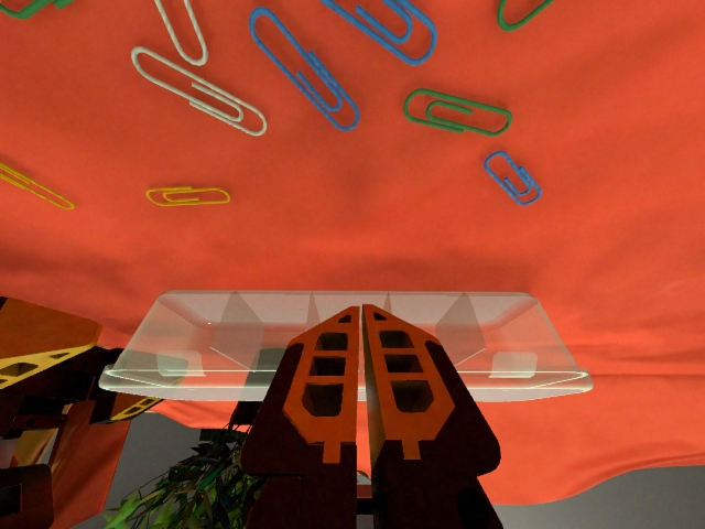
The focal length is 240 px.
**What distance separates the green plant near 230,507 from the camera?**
0.213m

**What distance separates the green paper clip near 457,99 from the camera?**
0.068m

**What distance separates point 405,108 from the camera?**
0.070m

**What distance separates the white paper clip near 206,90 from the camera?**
0.067m

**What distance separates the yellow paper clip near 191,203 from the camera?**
0.102m

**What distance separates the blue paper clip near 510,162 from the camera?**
0.085m

